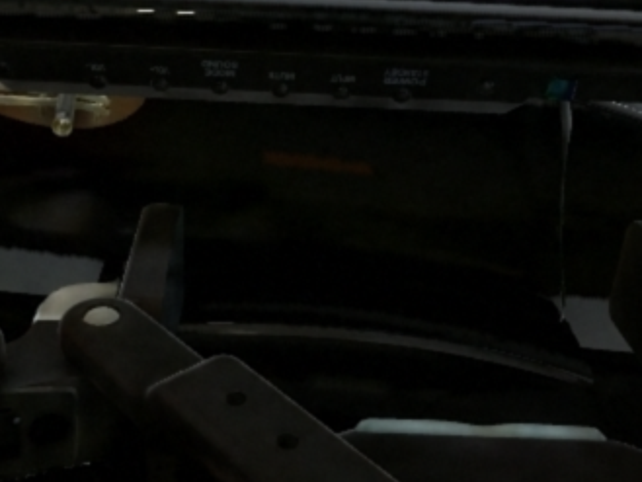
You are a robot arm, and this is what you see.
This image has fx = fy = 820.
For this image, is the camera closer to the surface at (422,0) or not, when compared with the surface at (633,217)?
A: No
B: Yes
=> B: Yes
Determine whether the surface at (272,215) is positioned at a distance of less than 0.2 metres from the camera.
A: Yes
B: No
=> B: No
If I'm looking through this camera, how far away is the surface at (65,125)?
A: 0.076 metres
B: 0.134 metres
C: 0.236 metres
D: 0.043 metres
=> C: 0.236 metres
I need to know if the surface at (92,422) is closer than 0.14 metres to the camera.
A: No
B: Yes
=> B: Yes
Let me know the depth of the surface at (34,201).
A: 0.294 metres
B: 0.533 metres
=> A: 0.294 metres
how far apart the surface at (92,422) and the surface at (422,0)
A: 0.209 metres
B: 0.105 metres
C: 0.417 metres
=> B: 0.105 metres
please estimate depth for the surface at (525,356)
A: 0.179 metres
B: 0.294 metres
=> B: 0.294 metres
